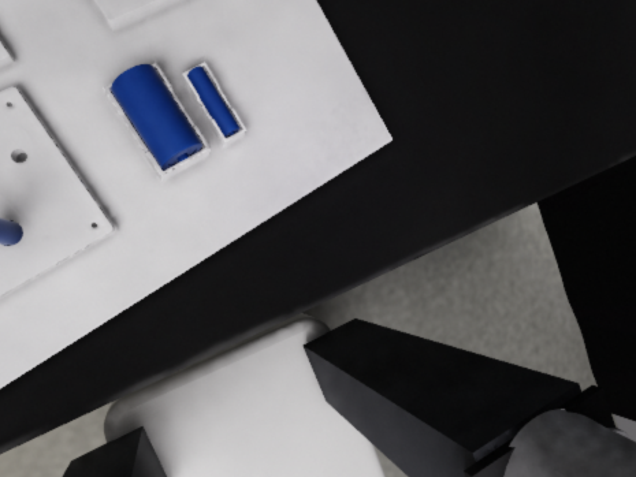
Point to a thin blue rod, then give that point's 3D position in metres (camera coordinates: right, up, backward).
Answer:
[201,86], at (-0.082, 0.106, -0.279)

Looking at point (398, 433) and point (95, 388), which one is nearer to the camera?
point (95, 388)

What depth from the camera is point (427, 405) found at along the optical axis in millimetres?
463

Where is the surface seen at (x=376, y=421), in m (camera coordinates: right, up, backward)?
(0.088, -0.278, -0.583)

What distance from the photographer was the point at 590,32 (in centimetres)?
43.9

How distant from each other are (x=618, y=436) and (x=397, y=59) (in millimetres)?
391

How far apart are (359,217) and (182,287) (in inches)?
6.08

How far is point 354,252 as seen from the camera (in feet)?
1.092

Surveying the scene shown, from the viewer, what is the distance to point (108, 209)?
0.264 meters

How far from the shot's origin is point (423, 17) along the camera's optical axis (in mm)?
371

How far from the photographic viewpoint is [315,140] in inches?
12.61

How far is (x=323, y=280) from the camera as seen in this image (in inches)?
12.66

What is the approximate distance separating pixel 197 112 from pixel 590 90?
395 millimetres

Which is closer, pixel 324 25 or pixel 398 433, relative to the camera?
pixel 324 25

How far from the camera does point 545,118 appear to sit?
412 millimetres

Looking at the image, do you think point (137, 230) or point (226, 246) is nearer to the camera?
point (137, 230)

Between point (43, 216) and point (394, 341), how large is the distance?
57.6cm

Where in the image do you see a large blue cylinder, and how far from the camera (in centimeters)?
(142, 107), 24.8 centimeters

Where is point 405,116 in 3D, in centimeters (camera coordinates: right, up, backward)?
(7.5, 10.5, -35.8)
